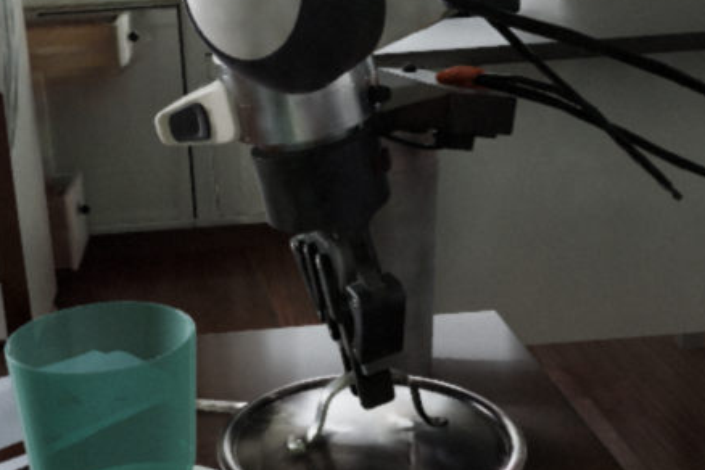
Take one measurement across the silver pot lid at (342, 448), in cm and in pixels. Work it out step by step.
Actual size ~ 19.1 cm
Edge pixels: (217, 448), (525, 448)
Size in the image = 525 - 217 = 308 px
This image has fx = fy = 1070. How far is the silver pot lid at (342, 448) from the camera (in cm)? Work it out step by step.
Depth = focal length * actual size / size in the image = 1070 * 19.1 / 308 = 66.4 cm
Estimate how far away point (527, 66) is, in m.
1.759
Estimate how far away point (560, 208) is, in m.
1.823
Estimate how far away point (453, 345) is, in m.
0.880
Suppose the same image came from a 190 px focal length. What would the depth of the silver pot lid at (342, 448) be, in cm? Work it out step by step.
Depth = focal length * actual size / size in the image = 190 * 19.1 / 308 = 11.8 cm
